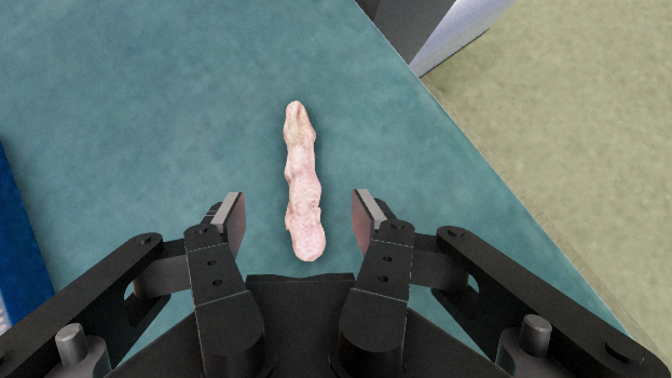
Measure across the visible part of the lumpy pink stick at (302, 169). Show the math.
Physical size ~ 7.6 cm
Endpoints: (301, 103), (303, 215)
Size in pixels = sqrt((303 - 301)**2 + (215 - 103)**2) = 112 px
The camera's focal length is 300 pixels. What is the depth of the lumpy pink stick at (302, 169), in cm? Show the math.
Distance = focal length * physical size / size in pixels = 300 * 7.6 / 112 = 20.4 cm
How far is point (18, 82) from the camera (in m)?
0.23
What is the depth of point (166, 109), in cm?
22.7
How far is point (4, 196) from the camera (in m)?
0.20
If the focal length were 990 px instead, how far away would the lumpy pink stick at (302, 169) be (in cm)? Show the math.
Distance = focal length * physical size / size in pixels = 990 * 7.6 / 112 = 67.2 cm
